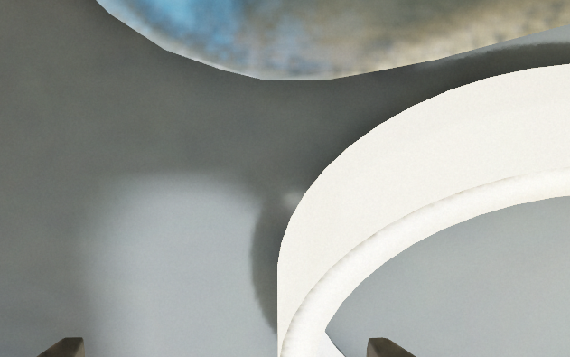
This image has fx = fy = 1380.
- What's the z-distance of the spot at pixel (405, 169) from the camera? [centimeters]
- That's 18.8 centimeters.
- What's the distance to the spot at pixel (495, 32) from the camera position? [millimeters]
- Depth: 147 millimeters.
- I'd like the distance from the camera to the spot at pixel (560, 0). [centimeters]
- About 14.1 centimeters.
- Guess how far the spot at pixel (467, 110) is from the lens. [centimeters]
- 18.9 centimeters or so.
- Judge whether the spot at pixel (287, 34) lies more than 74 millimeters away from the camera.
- Yep.
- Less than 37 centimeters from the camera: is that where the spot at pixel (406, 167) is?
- Yep.
